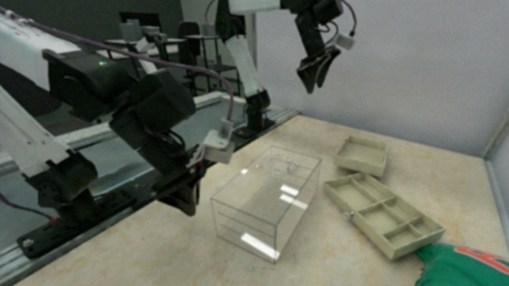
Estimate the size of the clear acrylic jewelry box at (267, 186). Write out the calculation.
True size ≈ 25.0 cm
Edges: (234, 245), (289, 150)
Size in pixels = sqrt((289 - 234)^2 + (245 - 150)^2) = 110 px
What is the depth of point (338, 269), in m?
0.40
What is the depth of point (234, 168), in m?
0.66
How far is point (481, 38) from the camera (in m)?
0.66
